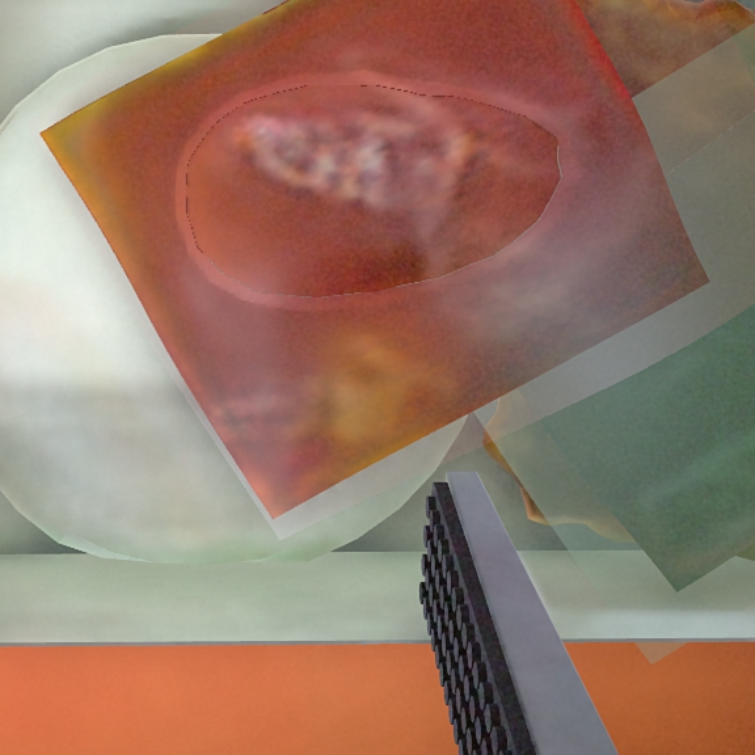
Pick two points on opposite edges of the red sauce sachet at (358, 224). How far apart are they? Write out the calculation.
Physical size ≈ 9.0 cm
Opposite edges: (142, 332), (732, 38)
Size in the image = sqrt((732 - 142)^2 + (332 - 38)^2) = 659 px
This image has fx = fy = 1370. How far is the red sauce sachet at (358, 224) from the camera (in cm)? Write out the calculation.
Distance from the camera = focal length * physical size / size in the image = 1370 * 9.0 / 659 = 18.7 cm
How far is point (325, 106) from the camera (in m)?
0.192
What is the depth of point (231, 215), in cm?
19.3
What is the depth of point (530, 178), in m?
0.190
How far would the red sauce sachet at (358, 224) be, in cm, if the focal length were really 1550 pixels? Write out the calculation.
Distance from the camera = focal length * physical size / size in the image = 1550 * 9.0 / 659 = 21.2 cm
